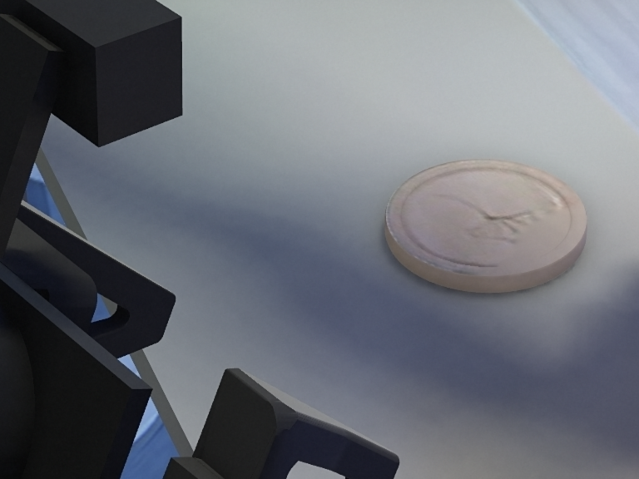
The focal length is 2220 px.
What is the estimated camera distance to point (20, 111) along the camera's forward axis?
1.528 ft

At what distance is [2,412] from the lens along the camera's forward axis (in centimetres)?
47.6

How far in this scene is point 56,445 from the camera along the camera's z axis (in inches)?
18.77

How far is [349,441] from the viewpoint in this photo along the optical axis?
515mm

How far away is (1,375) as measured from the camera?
1.566 ft

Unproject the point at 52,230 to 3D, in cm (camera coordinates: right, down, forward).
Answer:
(-6.8, -0.2, 56.3)

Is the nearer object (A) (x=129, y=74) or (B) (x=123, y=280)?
(A) (x=129, y=74)

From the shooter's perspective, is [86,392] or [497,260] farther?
[497,260]

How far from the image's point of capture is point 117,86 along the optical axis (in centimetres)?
46.2

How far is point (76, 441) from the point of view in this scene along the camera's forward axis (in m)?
0.472

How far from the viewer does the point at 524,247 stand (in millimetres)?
849

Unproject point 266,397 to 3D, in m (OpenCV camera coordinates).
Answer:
(-0.011, 0.034, 0.474)

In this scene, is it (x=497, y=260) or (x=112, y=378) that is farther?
(x=497, y=260)

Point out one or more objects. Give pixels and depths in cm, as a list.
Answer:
- round coaster (489,209): 86.9 cm

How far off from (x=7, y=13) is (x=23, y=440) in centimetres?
9.2

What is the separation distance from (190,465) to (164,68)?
8.7cm
